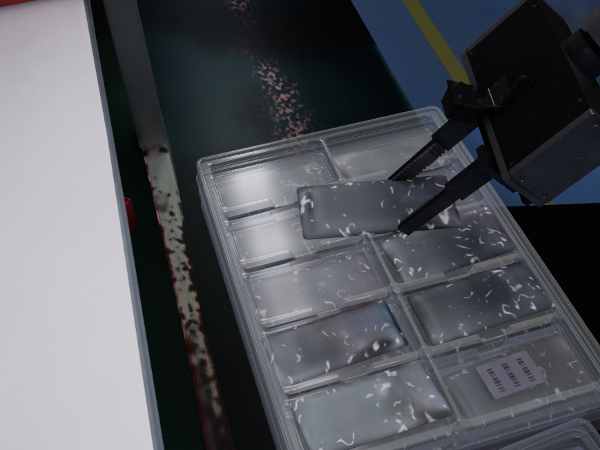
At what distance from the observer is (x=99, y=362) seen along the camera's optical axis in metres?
0.340

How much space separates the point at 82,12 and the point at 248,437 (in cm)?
42.6

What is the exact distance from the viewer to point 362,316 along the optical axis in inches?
31.73

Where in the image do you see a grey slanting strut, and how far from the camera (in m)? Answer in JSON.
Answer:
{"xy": [141, 79], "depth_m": 1.024}

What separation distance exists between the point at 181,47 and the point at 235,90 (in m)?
0.139

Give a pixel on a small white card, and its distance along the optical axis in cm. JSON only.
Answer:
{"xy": [515, 368], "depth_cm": 77.1}

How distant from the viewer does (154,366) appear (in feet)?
2.792

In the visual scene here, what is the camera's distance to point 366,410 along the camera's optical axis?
2.407 ft

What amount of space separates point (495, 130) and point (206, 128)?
0.546 meters

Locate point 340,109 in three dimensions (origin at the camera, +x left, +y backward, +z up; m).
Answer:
(-0.053, -1.126, 0.151)

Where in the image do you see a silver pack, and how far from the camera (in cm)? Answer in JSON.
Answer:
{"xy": [391, 205], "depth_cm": 71.7}

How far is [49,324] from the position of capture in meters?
0.355

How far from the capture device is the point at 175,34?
1.271m

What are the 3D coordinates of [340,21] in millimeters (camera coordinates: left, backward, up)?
(-59, -1274, 300)

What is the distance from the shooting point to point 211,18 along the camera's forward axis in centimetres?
129.7

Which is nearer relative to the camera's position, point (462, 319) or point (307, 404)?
point (307, 404)

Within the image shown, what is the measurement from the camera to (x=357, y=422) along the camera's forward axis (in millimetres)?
726

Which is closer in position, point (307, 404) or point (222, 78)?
point (307, 404)

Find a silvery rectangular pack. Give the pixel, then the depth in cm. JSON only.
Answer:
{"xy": [344, 335], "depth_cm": 79.1}

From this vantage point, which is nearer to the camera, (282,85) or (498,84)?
(498,84)

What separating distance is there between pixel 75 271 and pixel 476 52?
43.7 centimetres
